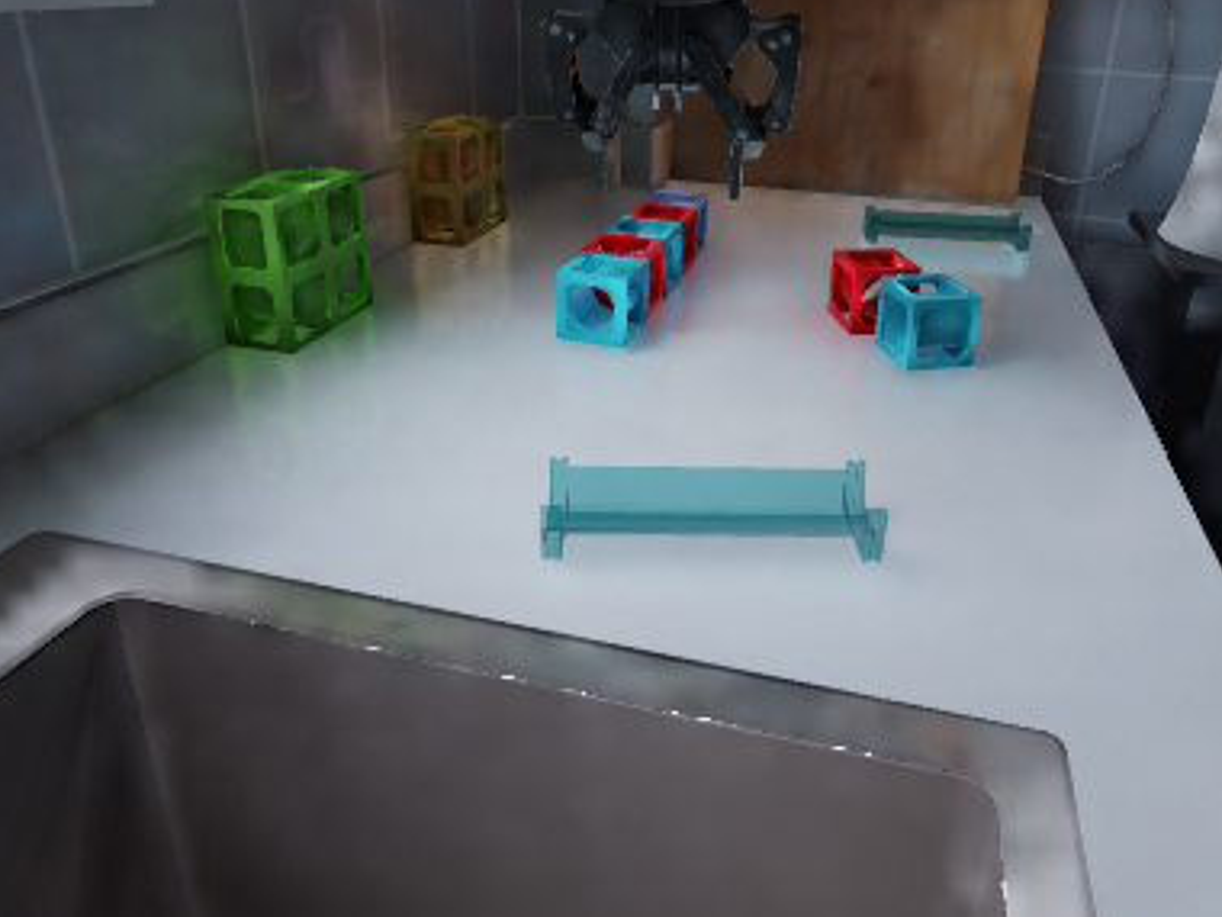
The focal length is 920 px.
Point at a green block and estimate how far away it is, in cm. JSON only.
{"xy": [287, 242], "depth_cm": 52.8}
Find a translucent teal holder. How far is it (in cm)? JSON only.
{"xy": [631, 487], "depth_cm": 39.5}
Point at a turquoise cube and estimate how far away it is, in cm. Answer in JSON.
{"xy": [609, 268], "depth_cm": 58.5}
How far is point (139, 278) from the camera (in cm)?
48.8
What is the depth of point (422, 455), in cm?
43.9
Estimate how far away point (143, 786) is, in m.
0.362
